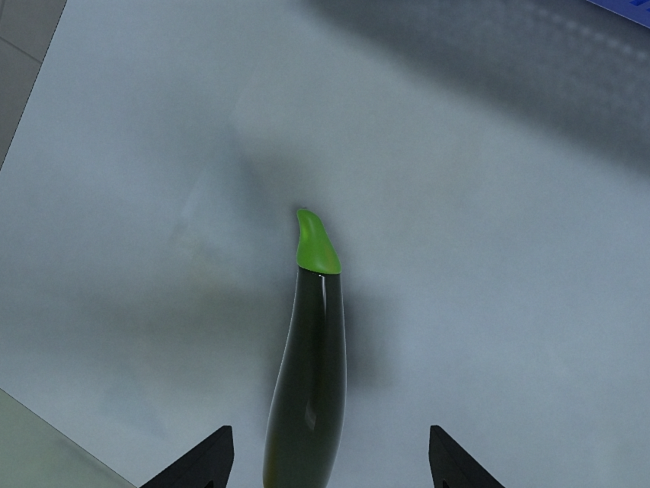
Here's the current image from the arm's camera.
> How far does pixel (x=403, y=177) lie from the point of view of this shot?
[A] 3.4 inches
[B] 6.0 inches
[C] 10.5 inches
B
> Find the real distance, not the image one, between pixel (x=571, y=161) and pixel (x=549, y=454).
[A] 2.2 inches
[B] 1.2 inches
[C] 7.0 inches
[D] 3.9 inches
C
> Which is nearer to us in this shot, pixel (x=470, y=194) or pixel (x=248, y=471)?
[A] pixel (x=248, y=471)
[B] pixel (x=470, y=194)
B
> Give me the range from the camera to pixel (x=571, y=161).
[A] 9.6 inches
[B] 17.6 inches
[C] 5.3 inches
C
